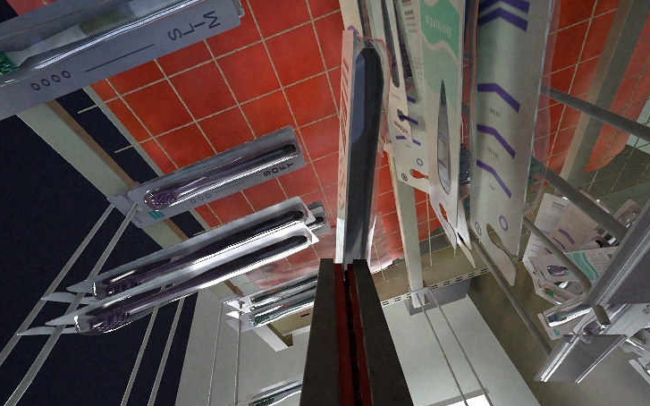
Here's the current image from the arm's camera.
**In this picture, how far from the camera is the toothbrush packet located at (363, 96)?
(1) 139 millimetres
(2) 70 millimetres
(3) 36 millimetres**
(2)

**Please report the distance between the lens and pixel (105, 165).
(1) 321 millimetres
(2) 173 millimetres**
(1)

**For pixel (274, 120) and the slim pack located at (510, 114), how much farther from the camera is the first?
(1) 155 millimetres
(2) 74 millimetres
(3) 327 millimetres**
(3)

**Which object has the greater depth, pixel (565, 38) or pixel (500, 55)?
(1) pixel (565, 38)
(2) pixel (500, 55)**
(1)

**More than 700 millimetres between the camera and pixel (130, 184)?
(1) No
(2) Yes**
(1)

**If I'm looking through this camera, how far away is pixel (242, 50)?
(1) 367 millimetres
(2) 218 millimetres
(3) 130 millimetres**
(1)

**Would you say pixel (328, 320) lies more than 200 millimetres from where the camera is?
(1) Yes
(2) No**
(2)

**How far apart, point to point, are the slim pack located at (510, 114) and the toothbrush packet located at (363, 96)?
(1) 36 millimetres
(2) 74 millimetres**
(2)

